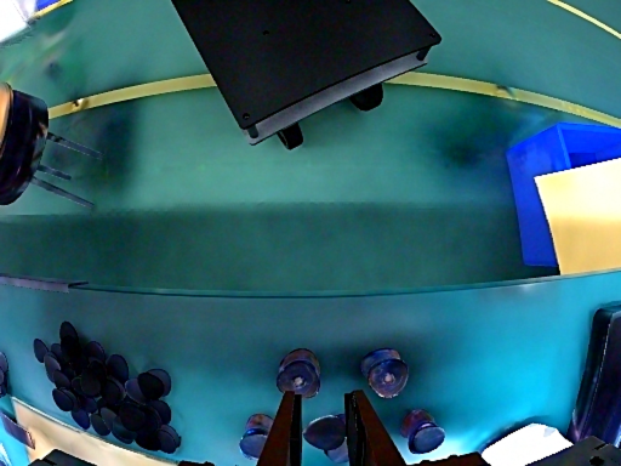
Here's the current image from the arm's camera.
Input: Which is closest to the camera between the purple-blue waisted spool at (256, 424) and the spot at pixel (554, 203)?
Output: purple-blue waisted spool at (256, 424)
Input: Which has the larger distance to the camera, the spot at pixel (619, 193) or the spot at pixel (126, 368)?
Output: spot at pixel (619, 193)
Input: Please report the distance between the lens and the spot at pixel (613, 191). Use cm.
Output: 63.2
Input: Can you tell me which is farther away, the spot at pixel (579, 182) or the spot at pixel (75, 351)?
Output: spot at pixel (579, 182)
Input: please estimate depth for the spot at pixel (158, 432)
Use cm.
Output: 16.3
